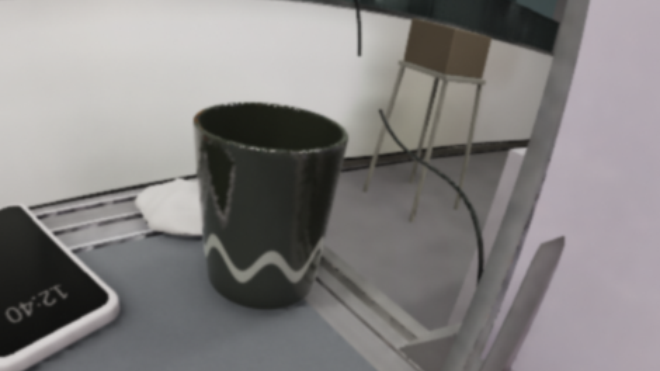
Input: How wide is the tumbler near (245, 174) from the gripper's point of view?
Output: Roughly 68 millimetres
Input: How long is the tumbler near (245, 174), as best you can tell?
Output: Roughly 120 millimetres
